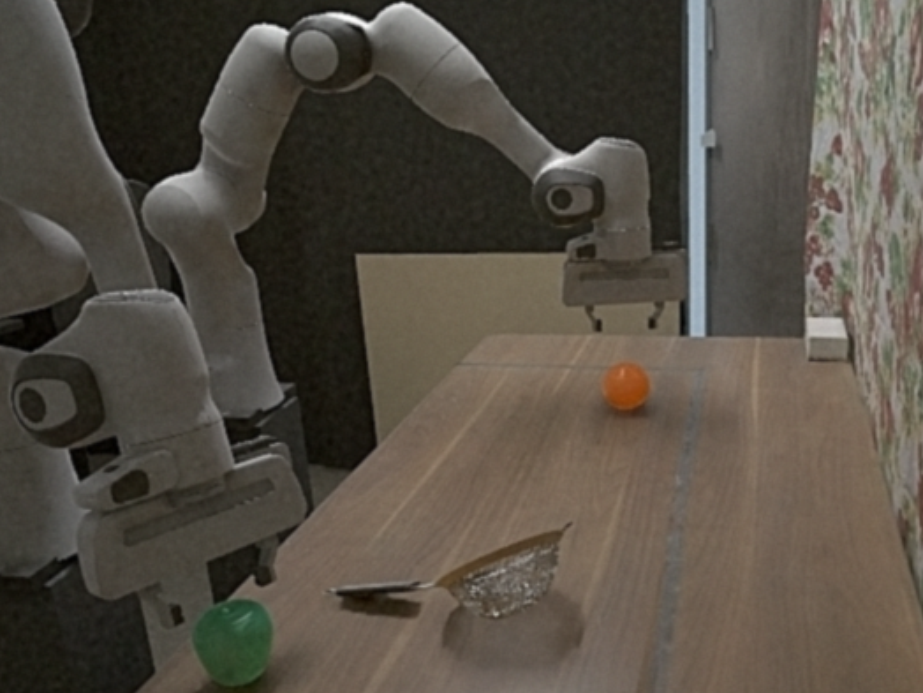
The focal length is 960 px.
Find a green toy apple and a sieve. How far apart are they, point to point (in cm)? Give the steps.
Green toy apple: at (242, 623), depth ≈ 87.7 cm
Sieve: at (450, 584), depth ≈ 95.6 cm
Gap in the image plane ≈ 17.8 cm
Depth gap = 95.6 − 87.7 = 7.9 cm
Total distance = √(gap in the image plane² + depth gap²) = √(17.8² + 7.9²) = 19.5 cm
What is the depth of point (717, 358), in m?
1.82
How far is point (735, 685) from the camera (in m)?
0.88
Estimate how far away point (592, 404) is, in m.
1.60
